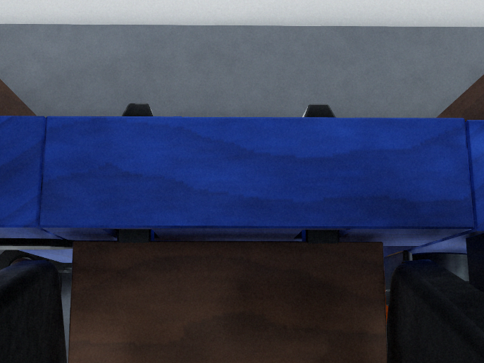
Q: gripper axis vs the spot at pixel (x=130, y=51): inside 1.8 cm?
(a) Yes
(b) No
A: b
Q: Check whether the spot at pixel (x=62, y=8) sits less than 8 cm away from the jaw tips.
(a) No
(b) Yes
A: a
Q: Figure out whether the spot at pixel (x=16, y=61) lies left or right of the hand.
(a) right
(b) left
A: b
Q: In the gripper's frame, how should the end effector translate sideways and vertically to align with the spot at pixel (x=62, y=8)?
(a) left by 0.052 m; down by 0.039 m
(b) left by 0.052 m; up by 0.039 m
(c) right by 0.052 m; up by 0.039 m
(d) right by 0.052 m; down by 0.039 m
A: b
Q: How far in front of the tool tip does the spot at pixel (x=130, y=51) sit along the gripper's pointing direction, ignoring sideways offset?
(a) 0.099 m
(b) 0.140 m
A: a
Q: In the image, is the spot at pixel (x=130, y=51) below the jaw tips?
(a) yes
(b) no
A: b
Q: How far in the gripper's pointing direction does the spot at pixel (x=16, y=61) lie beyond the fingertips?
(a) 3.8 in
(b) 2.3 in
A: a
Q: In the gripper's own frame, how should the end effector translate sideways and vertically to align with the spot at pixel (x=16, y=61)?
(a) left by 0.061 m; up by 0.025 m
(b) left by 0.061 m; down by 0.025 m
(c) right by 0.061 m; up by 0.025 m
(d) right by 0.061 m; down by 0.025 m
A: a
